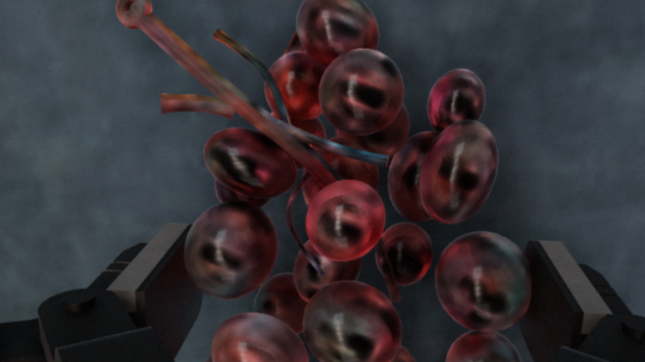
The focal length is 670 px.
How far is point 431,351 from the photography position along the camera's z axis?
0.187m

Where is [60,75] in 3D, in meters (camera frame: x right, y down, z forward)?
(-0.067, -0.027, 0.177)

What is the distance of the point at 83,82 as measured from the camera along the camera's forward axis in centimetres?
17.7

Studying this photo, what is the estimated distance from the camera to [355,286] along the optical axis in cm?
13.0

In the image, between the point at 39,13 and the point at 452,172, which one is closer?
the point at 452,172

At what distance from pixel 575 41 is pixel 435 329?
86mm

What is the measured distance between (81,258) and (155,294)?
0.256 feet

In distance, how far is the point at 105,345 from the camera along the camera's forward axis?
0.291ft

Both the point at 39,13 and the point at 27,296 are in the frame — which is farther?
the point at 27,296

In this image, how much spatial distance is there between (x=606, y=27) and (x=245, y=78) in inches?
3.55

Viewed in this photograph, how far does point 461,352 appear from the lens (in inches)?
6.02

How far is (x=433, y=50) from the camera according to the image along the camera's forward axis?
164mm

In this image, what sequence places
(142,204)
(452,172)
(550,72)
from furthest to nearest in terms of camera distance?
(142,204) → (550,72) → (452,172)

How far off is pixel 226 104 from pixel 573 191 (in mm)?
96

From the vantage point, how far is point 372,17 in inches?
5.33

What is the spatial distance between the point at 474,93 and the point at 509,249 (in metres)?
0.035

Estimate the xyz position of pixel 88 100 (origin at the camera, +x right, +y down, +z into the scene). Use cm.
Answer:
(-6.1, -2.1, 17.8)

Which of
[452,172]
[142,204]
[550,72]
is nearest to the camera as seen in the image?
[452,172]

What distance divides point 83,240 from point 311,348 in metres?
0.089

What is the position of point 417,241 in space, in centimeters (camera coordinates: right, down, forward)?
(2.1, 1.3, 14.7)

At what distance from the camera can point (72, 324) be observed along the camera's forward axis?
104 millimetres

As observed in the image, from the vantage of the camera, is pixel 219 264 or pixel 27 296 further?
pixel 27 296

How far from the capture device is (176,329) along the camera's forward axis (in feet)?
0.451
